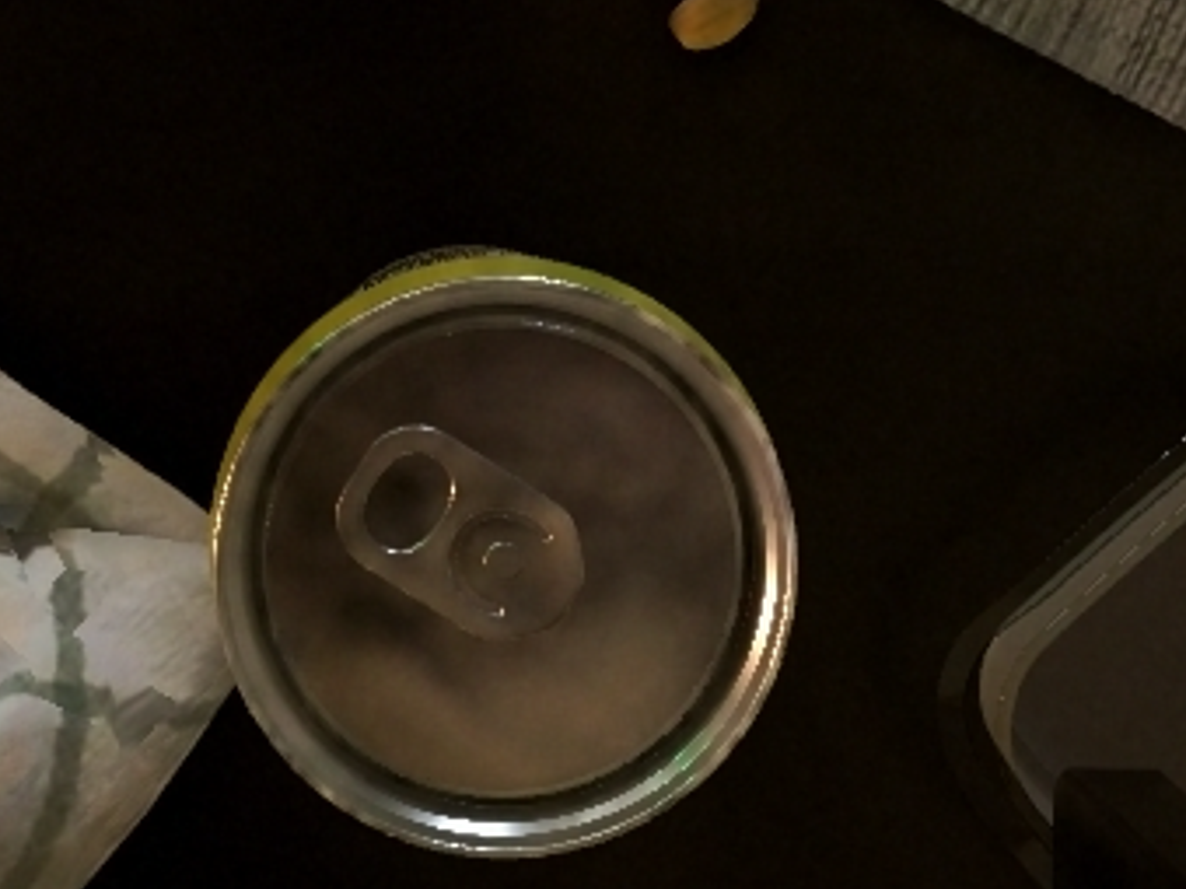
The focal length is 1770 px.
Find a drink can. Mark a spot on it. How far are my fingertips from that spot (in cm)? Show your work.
Where the fingertips would meet: pixel (432, 839), depth ≈ 13.6 cm
Drink can: pixel (540, 610), depth ≈ 16.4 cm
Forward = object depth − fingertip depth = 16.4 − 13.6 = 2.8 cm
Right of the fingertips ≈ 1.0 cm
Down from the fingertips ≈ -1.2 cm
Distance = √(forward² + right² + down²) = √(2.8² + 1.0² + (-1.2)²) = 3.2 cm
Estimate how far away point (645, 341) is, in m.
0.165
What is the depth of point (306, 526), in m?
0.165
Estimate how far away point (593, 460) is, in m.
0.165
